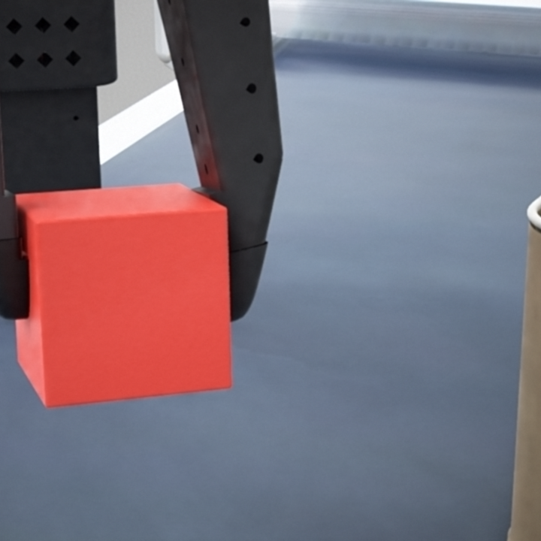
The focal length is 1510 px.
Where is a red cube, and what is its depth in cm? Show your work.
Position in the image: (126, 253)
Opposite edges: (30, 301), (229, 287)
Size in pixels = √((229 − 30)² + (301 − 287)²) = 199 px
Actual size ≈ 3.1 cm
Depth = focal length × actual size / size in pixels = 1510 × 3.1 / 199 = 23.5 cm
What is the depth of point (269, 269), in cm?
50.0
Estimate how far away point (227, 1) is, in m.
0.237
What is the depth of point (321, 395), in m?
0.411
